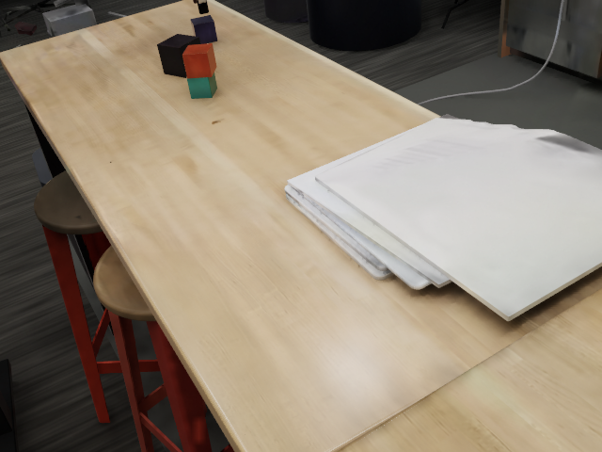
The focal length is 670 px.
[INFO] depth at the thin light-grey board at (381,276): 830 millimeters
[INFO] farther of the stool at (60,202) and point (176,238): the stool at (60,202)
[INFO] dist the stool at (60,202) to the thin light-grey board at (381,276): 1064 millimeters
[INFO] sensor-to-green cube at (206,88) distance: 1325 millimeters
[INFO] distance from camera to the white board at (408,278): 797 millimeters
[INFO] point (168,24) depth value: 1749 millimeters
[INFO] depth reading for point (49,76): 1539 millimeters
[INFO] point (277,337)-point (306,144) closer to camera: point (277,337)
